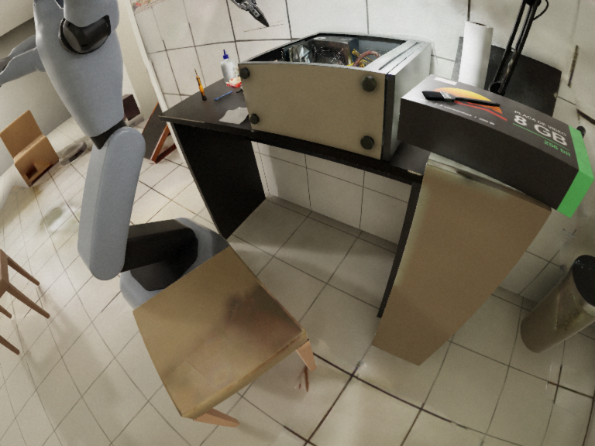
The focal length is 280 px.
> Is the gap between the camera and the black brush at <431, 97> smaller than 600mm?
Yes.
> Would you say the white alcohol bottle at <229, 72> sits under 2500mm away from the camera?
Yes.
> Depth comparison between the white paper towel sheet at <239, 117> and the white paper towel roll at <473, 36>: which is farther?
The white paper towel sheet.
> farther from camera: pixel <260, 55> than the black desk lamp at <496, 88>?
Yes.
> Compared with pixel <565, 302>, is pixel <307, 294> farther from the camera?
Yes.
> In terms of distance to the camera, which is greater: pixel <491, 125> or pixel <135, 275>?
Pixel <135, 275>.
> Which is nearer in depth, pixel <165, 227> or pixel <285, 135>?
Pixel <285, 135>.
